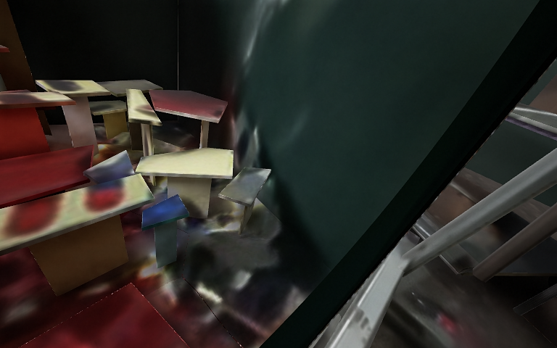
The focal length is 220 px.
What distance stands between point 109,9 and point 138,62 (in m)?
0.040

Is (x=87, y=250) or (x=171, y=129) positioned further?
(x=171, y=129)

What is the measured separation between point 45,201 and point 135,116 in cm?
5.7

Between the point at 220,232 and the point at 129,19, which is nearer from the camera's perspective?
the point at 220,232

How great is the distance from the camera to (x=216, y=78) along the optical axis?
0.582ft

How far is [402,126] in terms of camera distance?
0.301ft

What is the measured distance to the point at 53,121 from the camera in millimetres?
184

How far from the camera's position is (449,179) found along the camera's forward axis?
8.5 cm

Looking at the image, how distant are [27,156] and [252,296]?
12.9 centimetres

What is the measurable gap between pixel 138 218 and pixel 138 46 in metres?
0.153

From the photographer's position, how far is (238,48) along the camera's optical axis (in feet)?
0.495

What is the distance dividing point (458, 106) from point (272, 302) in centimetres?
11.8

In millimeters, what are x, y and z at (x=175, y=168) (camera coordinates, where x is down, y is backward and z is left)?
(-3, -115, 54)

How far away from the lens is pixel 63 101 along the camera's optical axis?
0.107 m

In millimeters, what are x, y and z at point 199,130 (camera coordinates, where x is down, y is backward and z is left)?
(-44, -218, 78)

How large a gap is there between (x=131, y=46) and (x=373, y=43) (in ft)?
0.654

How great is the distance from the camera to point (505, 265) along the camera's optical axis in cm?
47.5

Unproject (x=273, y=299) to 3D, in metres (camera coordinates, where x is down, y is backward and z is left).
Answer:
(0.065, -0.114, 0.002)

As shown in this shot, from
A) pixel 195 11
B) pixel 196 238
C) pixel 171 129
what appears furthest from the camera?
pixel 171 129

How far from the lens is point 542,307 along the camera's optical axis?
25.35 inches

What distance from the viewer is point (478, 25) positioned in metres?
0.070

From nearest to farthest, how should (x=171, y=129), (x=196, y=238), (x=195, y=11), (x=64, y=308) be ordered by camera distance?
1. (x=64, y=308)
2. (x=196, y=238)
3. (x=195, y=11)
4. (x=171, y=129)

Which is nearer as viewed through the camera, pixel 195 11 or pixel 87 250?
pixel 87 250
